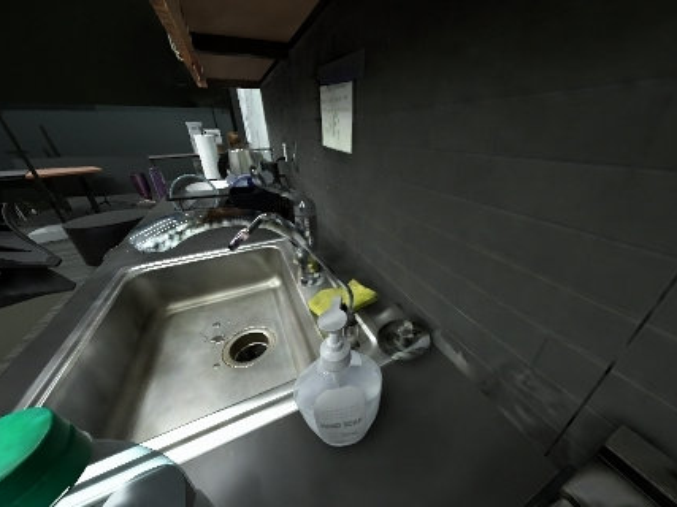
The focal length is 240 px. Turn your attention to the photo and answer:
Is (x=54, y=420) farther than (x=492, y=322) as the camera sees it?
No

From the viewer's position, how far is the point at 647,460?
0.472 feet

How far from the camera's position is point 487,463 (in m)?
0.240

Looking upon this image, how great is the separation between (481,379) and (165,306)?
0.768 meters

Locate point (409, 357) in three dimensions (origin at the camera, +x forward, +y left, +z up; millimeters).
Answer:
(345, -109, -154)

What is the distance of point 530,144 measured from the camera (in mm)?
193

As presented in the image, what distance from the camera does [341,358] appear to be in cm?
21.6

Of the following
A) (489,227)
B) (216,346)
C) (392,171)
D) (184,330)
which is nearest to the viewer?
(489,227)

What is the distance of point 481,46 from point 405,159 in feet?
0.484

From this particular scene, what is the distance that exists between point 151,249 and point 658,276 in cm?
52.6

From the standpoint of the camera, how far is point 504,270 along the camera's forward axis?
0.238m

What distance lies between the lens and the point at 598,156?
156 mm

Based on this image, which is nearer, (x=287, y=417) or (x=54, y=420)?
(x=54, y=420)

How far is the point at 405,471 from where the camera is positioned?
242mm

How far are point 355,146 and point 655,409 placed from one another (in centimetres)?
49.5

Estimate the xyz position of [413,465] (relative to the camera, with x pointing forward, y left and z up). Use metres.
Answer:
(0.246, -0.081, -0.223)

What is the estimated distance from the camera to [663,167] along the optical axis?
131 millimetres
